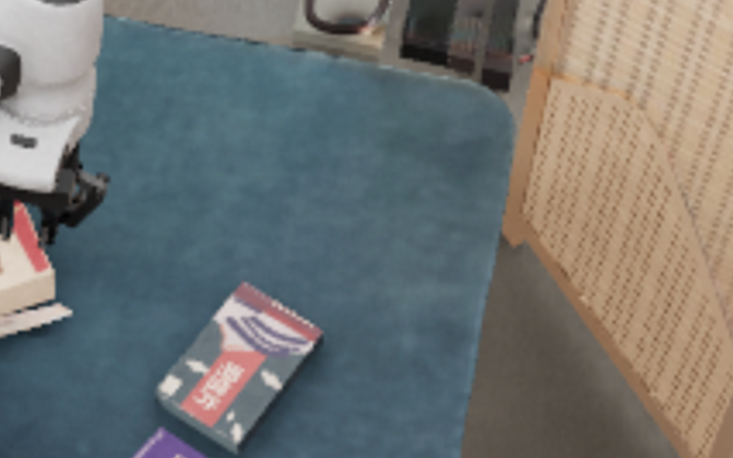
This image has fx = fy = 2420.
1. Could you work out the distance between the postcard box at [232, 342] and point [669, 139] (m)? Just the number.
0.68
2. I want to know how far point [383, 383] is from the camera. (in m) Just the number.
2.27
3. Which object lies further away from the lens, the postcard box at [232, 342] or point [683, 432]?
point [683, 432]
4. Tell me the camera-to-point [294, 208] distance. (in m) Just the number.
2.37
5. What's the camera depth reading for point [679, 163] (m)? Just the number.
2.71
